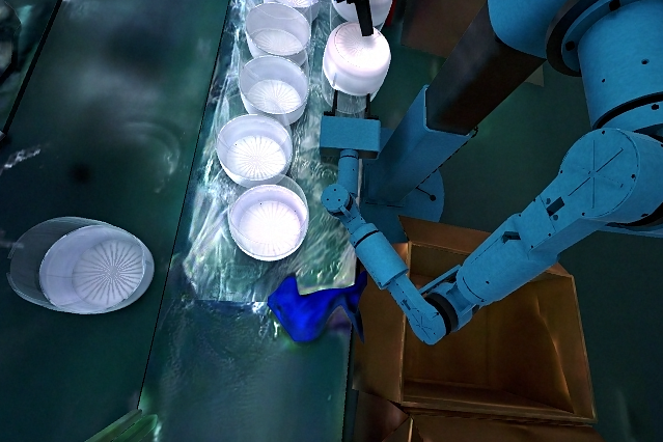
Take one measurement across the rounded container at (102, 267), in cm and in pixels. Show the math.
Physical size ≈ 15.4 cm
Opposite edges: (73, 313), (87, 219)
Size in the image = sqrt((87 - 73)^2 + (313 - 219)^2) = 95 px
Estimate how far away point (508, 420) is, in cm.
99.4
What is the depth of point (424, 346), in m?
1.55
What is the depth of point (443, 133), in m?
0.88
